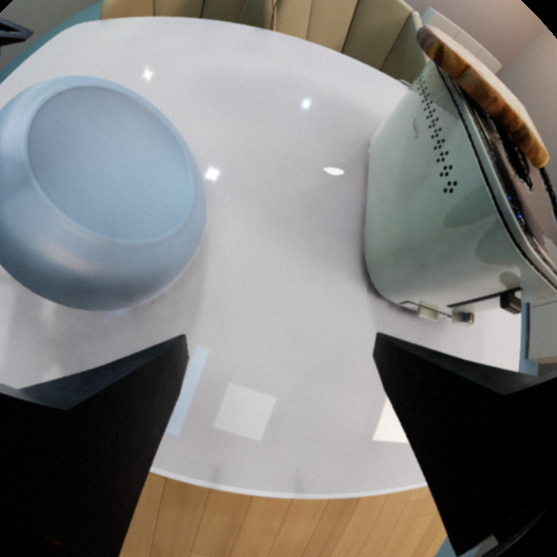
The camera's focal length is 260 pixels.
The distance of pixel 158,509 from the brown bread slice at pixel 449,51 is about 142.9 centimetres.
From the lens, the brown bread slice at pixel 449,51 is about 10.3 centimetres away.
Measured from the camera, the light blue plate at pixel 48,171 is 8.9 centimetres away.
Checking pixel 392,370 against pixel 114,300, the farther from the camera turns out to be pixel 114,300.
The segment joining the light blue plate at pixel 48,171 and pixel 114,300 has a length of 8.5 centimetres.
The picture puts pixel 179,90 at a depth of 27.8 centimetres.
